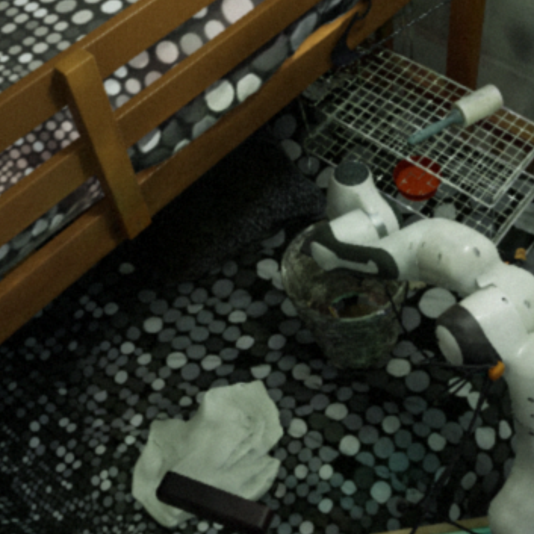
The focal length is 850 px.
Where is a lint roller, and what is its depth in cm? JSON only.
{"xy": [463, 108], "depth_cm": 187.9}
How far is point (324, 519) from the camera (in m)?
1.752
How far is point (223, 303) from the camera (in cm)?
209.4
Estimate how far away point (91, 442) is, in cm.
185.2
